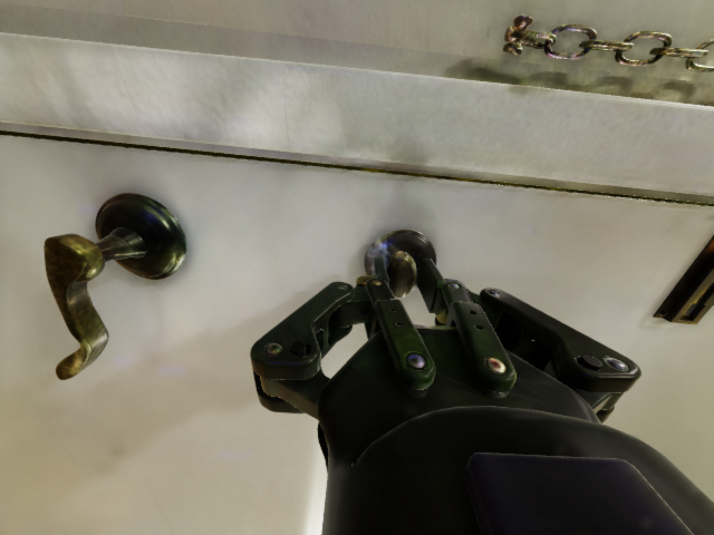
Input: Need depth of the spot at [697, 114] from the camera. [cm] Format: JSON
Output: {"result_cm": 12.7}
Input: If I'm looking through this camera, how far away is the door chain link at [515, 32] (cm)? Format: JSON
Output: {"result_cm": 11.8}
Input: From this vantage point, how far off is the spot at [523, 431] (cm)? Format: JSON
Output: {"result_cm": 3.7}
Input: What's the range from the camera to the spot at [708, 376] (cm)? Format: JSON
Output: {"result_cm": 22.4}
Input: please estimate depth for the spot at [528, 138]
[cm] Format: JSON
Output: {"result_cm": 13.7}
